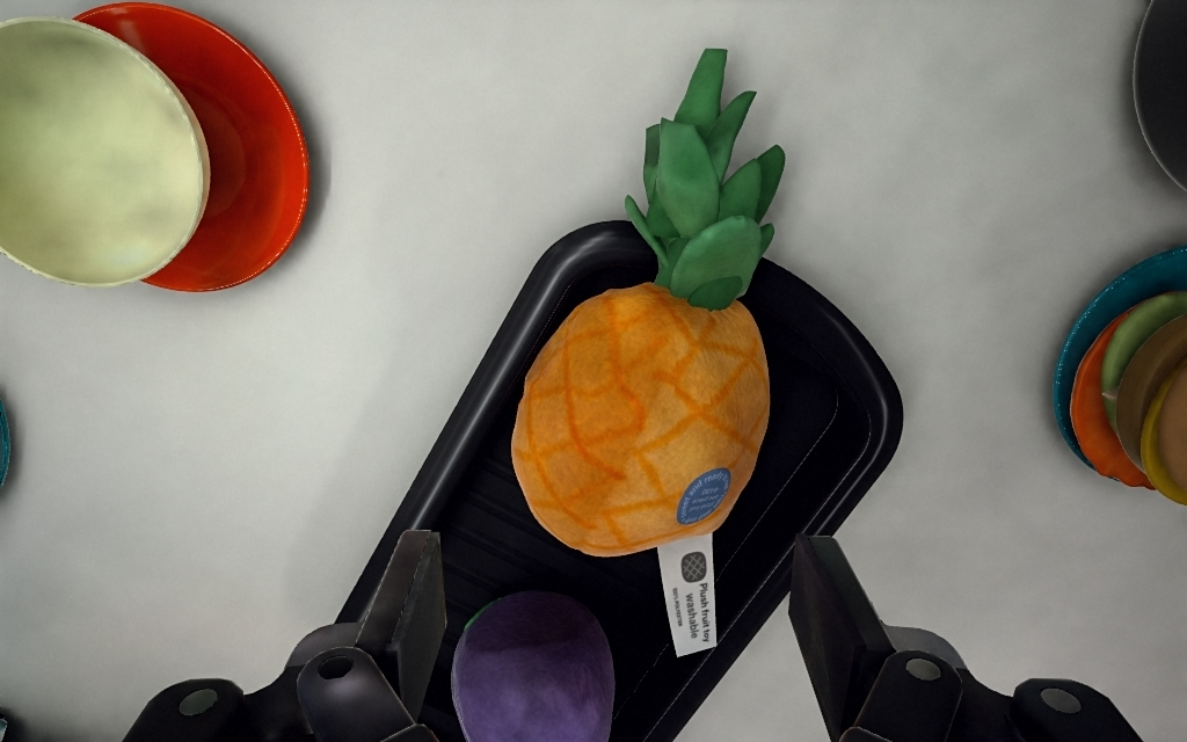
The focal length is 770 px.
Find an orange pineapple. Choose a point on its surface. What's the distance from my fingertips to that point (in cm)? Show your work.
Where the fingertips would meet: pixel (616, 551), depth ≈ 17.6 cm
Orange pineapple: pixel (655, 427), depth ≈ 22.1 cm
Ahead = object depth − fingertip depth = 22.1 − 17.6 = 4.5 cm
Right of the fingertips ≈ 1.3 cm
Down from the fingertips ≈ -2.5 cm
Straight-line distance = √(ahead² + right² + down²) = √(4.5² + 1.3² + (-2.5)²) = 5.3 cm
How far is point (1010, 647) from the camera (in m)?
0.352
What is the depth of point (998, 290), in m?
0.297
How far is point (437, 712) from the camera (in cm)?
33.3
